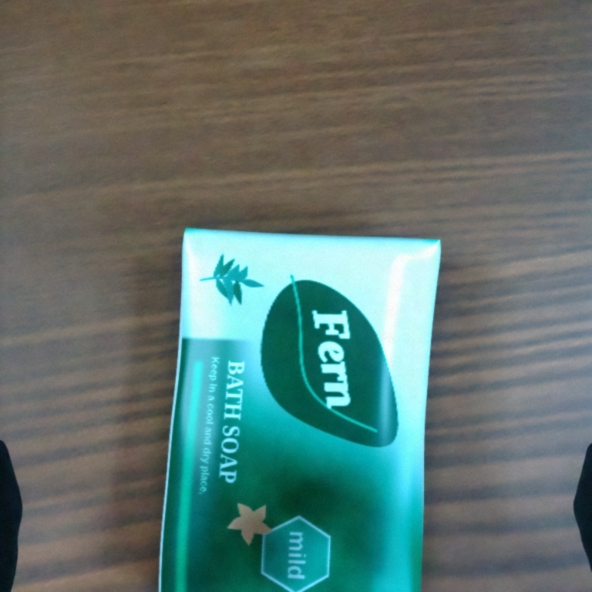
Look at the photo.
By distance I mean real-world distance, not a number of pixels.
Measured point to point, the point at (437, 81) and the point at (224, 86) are 5.4cm apart.
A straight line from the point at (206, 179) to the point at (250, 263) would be 4.0cm long.
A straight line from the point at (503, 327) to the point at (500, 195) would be 3.3cm long.
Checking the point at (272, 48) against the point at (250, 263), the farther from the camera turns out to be the point at (272, 48).
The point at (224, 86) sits 17.8cm from the camera.
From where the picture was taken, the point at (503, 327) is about 17.2cm away.
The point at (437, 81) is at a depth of 17.8cm.
